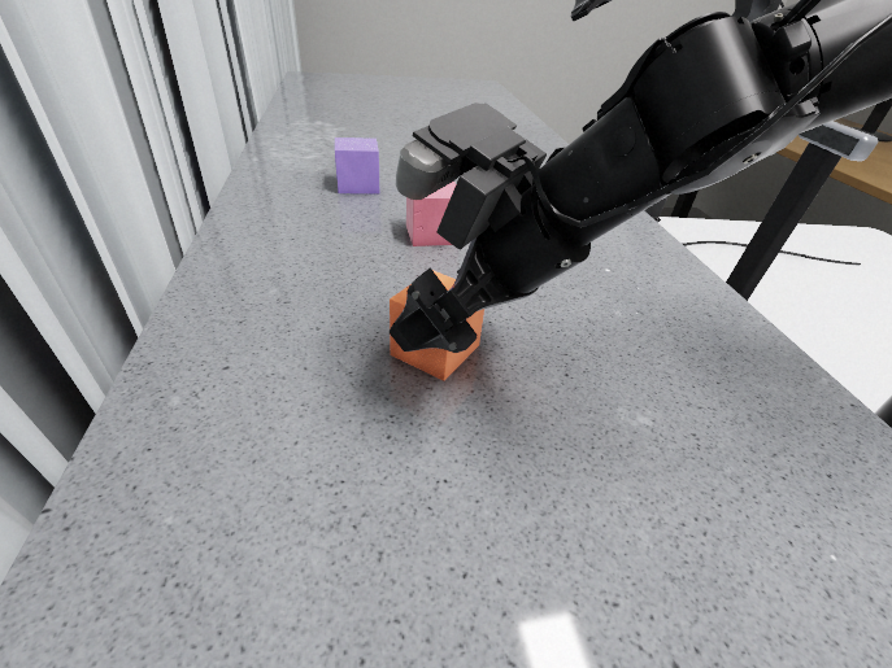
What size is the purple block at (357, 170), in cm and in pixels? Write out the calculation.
Real size ~ 8.2 cm
Endpoints: (357, 137), (357, 193)
Apparent size = 193 - 137 = 56 px
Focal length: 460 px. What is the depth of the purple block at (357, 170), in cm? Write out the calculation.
Depth = focal length * real size / apparent size = 460 * 8.2 / 56 = 67.4 cm
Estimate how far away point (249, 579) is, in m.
0.260
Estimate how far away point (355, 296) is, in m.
0.482
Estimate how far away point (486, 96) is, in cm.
126.6
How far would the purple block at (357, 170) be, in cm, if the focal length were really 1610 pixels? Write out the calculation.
Depth = focal length * real size / apparent size = 1610 * 8.2 / 56 = 235.7 cm
